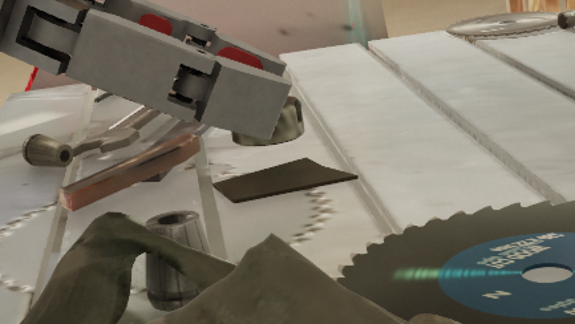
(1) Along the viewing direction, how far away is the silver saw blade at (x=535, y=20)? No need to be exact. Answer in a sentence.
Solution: The camera is separated from the silver saw blade at (x=535, y=20) by 108 cm.
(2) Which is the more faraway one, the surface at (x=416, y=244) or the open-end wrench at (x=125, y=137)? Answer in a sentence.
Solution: For the surface at (x=416, y=244) versus the open-end wrench at (x=125, y=137), the deeper object is the open-end wrench at (x=125, y=137).
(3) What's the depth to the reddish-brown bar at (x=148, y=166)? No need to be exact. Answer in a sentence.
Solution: Measured from the camera, the reddish-brown bar at (x=148, y=166) is 70 cm away.
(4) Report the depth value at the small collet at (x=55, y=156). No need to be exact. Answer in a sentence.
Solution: From the look of it, the small collet at (x=55, y=156) is 77 cm from the camera.
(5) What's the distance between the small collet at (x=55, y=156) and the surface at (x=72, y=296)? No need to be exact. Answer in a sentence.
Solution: The Euclidean distance from the small collet at (x=55, y=156) to the surface at (x=72, y=296) measures 31 cm.
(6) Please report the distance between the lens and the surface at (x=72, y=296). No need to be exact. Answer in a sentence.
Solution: The picture puts the surface at (x=72, y=296) at a depth of 46 cm.
